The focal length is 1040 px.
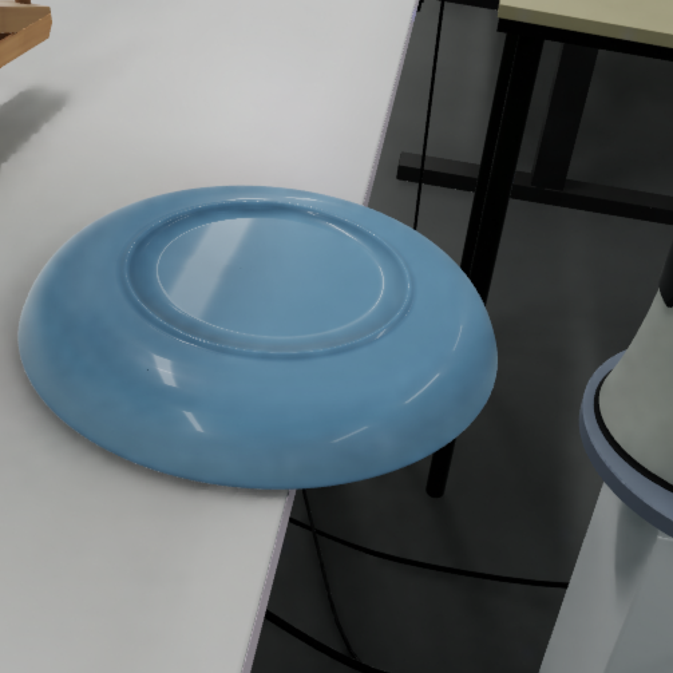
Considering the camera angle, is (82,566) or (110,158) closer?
(82,566)

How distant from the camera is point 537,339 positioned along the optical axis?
5.982 ft

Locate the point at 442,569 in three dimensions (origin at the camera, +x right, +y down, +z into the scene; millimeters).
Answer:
(138, 304, 1347)

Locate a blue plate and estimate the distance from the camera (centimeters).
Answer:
(313, 286), 42.3 centimeters

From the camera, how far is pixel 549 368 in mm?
1754

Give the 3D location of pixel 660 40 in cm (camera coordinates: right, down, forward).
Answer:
(32.7, -29.8, 104.4)

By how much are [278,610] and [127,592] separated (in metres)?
0.990

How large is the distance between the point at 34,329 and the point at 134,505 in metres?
0.090

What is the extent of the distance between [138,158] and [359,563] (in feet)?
2.933

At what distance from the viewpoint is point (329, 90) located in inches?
26.25

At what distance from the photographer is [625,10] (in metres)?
1.086

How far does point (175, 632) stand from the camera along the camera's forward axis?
1.029 feet

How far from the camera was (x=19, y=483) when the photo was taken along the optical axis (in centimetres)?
35.8

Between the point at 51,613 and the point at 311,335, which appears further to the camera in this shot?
the point at 311,335

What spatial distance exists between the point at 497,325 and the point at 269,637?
0.798 meters

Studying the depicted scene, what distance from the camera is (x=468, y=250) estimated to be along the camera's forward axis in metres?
1.690

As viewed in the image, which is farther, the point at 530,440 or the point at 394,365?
the point at 530,440

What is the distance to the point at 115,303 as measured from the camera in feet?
1.313
